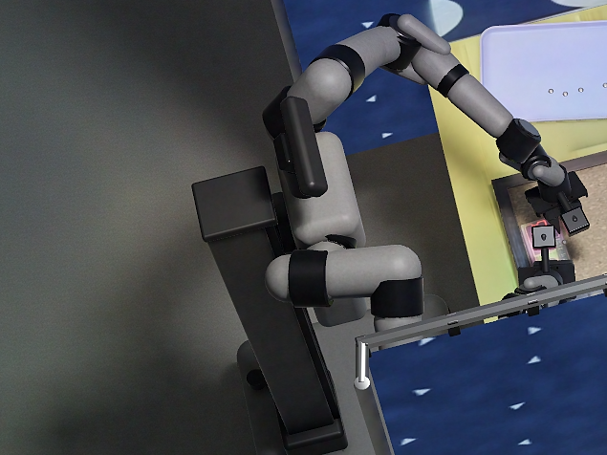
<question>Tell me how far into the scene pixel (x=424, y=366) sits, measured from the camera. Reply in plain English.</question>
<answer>Maybe 2.75 m.</answer>
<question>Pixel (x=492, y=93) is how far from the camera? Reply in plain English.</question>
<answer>The camera is 3.88 m from pixel (x=492, y=93).</answer>
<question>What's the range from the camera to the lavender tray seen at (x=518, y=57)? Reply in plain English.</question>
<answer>Estimated at 3.91 m.</answer>
